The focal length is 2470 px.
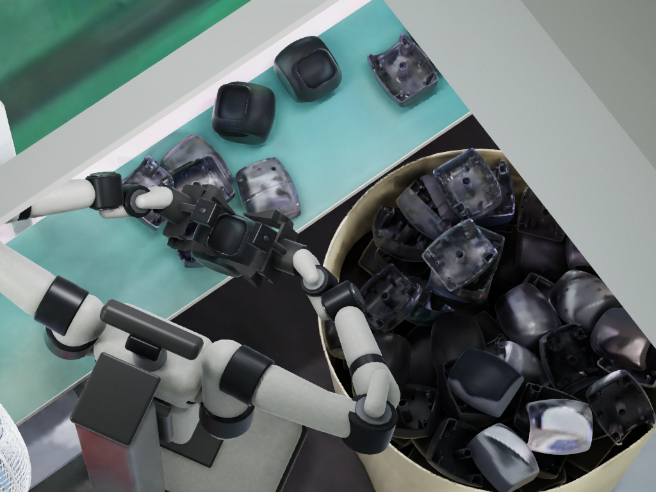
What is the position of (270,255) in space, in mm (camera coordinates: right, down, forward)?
(-102, 17, 4420)

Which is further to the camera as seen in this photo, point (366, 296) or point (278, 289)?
point (278, 289)

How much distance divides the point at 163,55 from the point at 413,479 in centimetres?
96.0

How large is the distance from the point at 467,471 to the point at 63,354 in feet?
2.916

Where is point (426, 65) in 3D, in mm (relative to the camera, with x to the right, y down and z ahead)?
(191, -351, 4792)

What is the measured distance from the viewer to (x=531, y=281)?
4.930m

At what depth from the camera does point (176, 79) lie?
388.9 cm

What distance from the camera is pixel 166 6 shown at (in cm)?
486.1

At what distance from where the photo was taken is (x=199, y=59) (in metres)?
3.900

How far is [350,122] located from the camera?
4804 millimetres

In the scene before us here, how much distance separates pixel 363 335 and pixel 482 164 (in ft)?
2.235

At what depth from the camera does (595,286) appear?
4.829 metres

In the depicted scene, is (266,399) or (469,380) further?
(469,380)

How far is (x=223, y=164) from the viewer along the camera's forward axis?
15.511ft

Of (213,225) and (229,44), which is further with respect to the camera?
(213,225)

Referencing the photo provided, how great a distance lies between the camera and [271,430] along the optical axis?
5118 millimetres

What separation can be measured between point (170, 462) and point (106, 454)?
86.0cm
